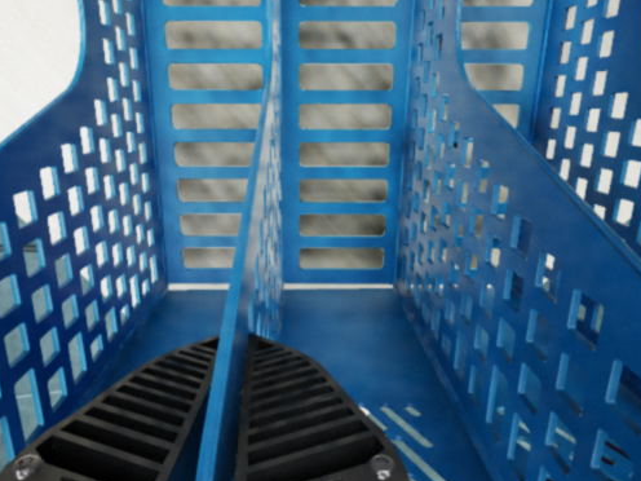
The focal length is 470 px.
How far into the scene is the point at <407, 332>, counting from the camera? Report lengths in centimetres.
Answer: 27.6
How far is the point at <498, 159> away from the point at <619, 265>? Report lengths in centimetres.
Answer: 7.0
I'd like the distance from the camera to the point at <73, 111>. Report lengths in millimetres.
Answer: 192
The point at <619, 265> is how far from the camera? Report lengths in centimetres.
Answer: 10.4
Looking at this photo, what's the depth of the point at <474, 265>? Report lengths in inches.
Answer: 14.3
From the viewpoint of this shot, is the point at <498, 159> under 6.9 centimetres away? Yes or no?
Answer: No
